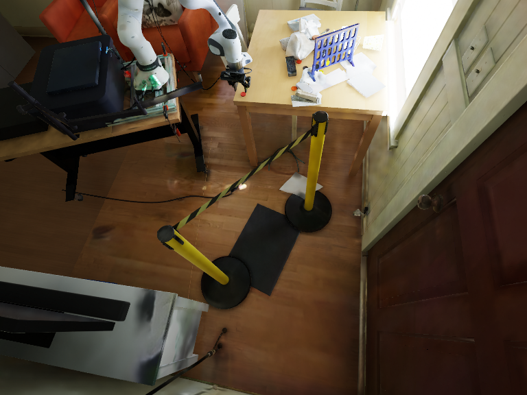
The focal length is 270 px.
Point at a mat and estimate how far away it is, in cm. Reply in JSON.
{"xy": [263, 228], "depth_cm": 202.7}
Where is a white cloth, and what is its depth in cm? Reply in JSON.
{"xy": [305, 46], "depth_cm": 169.2}
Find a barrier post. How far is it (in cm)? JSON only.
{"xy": [232, 282], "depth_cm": 181.4}
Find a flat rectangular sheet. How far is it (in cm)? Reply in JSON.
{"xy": [350, 70], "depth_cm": 162.3}
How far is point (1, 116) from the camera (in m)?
1.611
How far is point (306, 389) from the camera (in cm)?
157.9
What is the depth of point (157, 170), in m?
2.343
